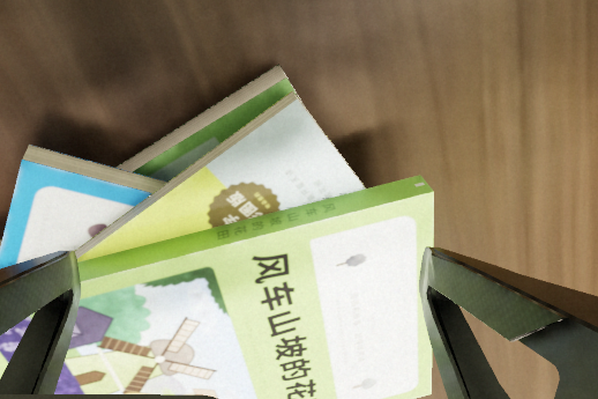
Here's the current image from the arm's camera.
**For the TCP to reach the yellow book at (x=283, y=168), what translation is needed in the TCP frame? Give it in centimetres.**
right: 1.3cm, up: 0.1cm, forward: 7.9cm

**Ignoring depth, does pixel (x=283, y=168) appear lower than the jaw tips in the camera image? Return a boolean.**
false

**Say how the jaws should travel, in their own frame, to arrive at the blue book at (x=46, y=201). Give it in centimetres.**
left: 8.8cm, down: 1.3cm, forward: 7.5cm

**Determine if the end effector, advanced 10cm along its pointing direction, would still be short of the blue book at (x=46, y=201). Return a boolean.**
false

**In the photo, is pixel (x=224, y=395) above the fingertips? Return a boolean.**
false

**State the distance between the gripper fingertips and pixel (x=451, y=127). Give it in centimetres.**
17.1cm

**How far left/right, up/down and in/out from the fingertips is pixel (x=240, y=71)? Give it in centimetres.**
left: 0.6cm, up: 3.5cm, forward: 11.8cm

